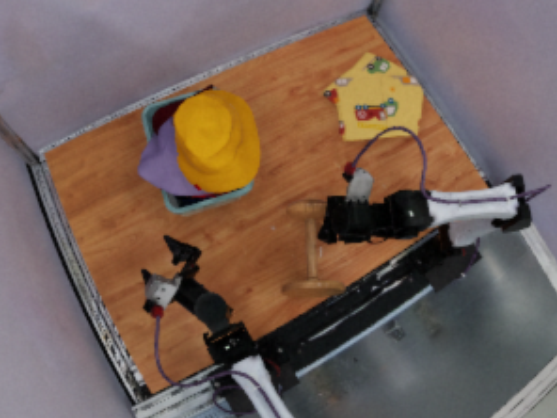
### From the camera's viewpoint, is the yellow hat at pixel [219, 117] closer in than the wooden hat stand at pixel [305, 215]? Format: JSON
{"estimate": true}

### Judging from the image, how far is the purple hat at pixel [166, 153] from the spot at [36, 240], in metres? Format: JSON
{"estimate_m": 0.410}

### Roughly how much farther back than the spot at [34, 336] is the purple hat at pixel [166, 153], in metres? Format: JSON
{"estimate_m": 0.270}

